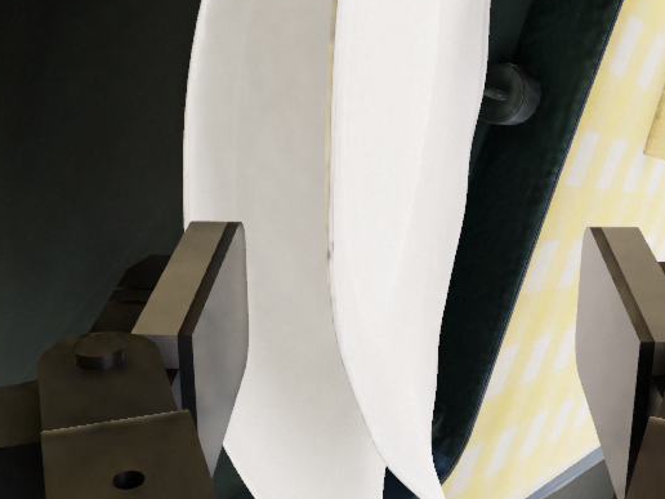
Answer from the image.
Looking at this photo, what's the depth of the surface at (579, 304)?
A: 93 mm
B: 32 mm
C: 158 mm
D: 54 mm
Answer: C: 158 mm
What is the distance between the camera and the white plate @ (419, 117)?
A: 288 mm
B: 2713 mm
C: 1285 mm
D: 608 mm
Answer: A: 288 mm
Tell me how far it is between the surface at (56, 183) and the white plate @ (419, 117).
A: 101 mm
B: 47 mm
Answer: A: 101 mm
depth of the surface at (331, 196)
A: 97 mm
B: 162 mm
Answer: B: 162 mm
Distance to the surface at (538, 387) exceeds distance to the surface at (451, 191) by how much?
A: 824 mm
B: 174 mm
C: 491 mm
D: 292 mm
Answer: D: 292 mm
